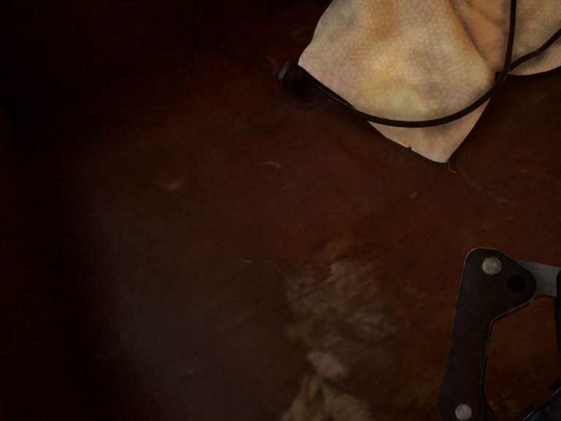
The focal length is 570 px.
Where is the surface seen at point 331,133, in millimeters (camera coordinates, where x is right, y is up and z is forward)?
(37, 56, 416)

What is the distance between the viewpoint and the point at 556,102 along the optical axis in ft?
1.346

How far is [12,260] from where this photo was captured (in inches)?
12.36

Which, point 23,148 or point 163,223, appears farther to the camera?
point 23,148

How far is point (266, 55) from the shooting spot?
470 mm

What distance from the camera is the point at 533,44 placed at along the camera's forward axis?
16.97 inches

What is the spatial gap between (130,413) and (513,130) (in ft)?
1.021

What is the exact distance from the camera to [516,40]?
43.3cm

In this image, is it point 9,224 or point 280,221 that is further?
point 280,221

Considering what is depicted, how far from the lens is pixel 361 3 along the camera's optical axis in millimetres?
406

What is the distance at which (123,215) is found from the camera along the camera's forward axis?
0.395 m

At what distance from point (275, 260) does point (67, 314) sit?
134 mm

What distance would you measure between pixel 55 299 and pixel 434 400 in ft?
0.782

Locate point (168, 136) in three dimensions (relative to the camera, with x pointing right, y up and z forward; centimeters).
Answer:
(-8.5, 5.6, 43.1)

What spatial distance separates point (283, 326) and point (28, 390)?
0.141 metres

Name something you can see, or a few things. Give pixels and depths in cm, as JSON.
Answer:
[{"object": "black cord", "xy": [290, 72], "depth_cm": 43.3}]

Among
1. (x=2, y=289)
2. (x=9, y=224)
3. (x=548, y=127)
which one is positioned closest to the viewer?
(x=2, y=289)

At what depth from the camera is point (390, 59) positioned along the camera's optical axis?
395 millimetres
